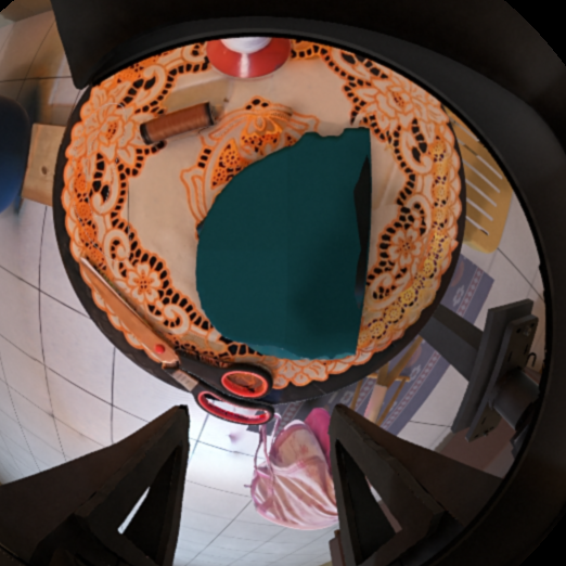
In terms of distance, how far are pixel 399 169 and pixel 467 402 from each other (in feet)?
1.075

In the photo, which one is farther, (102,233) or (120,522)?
(102,233)

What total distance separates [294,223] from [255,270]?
4.8 cm

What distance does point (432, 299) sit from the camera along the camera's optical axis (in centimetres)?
24.4

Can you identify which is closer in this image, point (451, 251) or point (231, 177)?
point (231, 177)

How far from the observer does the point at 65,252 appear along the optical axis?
0.198 m

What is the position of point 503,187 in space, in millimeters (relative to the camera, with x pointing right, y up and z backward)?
(551, 237, -457)

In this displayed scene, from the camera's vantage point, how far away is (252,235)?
0.649 feet

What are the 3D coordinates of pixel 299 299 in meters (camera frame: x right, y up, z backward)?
(0.014, -0.014, -0.216)

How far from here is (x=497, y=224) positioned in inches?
18.99

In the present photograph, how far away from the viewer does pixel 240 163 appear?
0.194m

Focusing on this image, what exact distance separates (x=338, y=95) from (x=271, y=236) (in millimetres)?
140

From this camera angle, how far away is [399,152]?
201 millimetres

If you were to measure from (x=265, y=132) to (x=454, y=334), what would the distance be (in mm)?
395

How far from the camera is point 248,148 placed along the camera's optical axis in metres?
0.191

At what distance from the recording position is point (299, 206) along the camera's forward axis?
0.194 m

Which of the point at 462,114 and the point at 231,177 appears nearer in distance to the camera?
the point at 462,114
